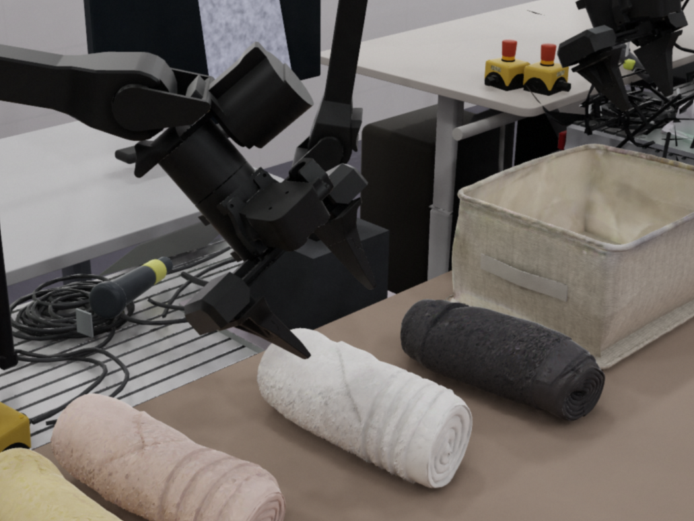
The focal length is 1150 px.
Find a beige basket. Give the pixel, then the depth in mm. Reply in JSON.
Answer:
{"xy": [645, 252], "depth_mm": 1182}

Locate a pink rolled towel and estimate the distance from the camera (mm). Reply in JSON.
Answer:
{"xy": [224, 491], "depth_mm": 881}

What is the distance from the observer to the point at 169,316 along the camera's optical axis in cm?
161.5

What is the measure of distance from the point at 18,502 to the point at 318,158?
71.3cm

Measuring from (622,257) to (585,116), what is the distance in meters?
1.228

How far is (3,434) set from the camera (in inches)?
48.82

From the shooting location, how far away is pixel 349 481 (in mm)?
1012

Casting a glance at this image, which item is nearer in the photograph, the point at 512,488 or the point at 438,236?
the point at 512,488

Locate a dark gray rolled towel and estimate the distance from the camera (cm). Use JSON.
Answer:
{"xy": [451, 338], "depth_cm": 114.8}

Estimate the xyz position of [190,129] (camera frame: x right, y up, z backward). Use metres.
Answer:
(-0.125, 0.105, -0.919)

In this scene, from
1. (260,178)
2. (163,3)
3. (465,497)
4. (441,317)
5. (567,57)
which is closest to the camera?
(260,178)

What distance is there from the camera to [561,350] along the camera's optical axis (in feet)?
3.583

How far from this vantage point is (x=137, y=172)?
36.67 inches

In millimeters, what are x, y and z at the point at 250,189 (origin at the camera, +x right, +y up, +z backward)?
(-79, 58, -928)

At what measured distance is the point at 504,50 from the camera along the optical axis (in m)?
2.585

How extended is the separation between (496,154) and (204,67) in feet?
2.632

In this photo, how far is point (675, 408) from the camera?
1134 mm

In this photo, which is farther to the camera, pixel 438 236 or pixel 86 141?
pixel 438 236

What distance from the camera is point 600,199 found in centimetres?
146.9

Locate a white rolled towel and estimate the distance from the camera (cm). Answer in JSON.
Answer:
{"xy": [390, 421], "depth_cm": 98.9}

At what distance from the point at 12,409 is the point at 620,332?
0.675 metres
